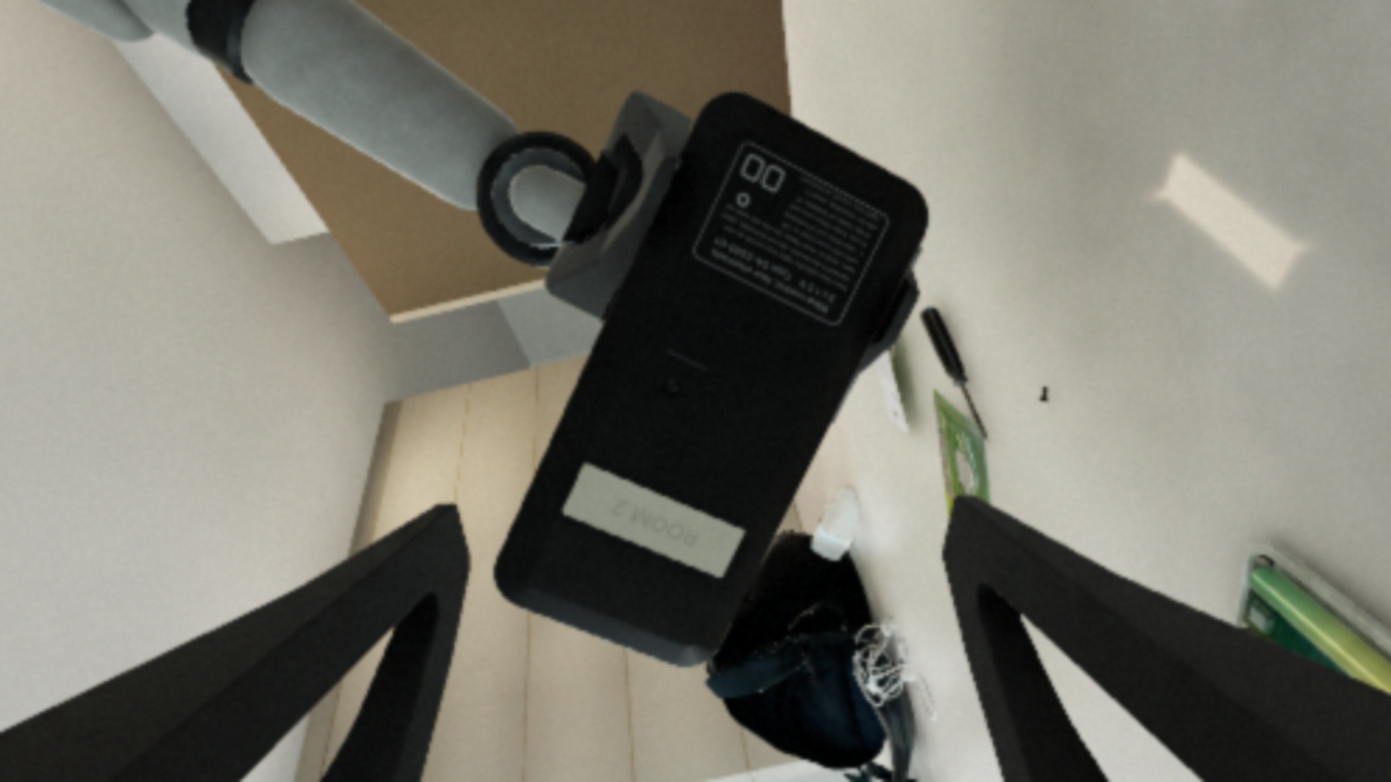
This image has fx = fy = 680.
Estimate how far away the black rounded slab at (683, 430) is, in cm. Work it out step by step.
Physical size: about 12.6 cm
Opposite edges: (583, 631), (830, 138)
Apparent size = sqrt((830 - 583)^2 + (631 - 138)^2) = 551 px
Depth = focal length * physical size / apparent size = 680 * 12.6 / 551 = 15.5 cm
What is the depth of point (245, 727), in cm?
6.4
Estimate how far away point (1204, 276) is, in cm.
19.0
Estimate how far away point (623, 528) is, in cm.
15.6
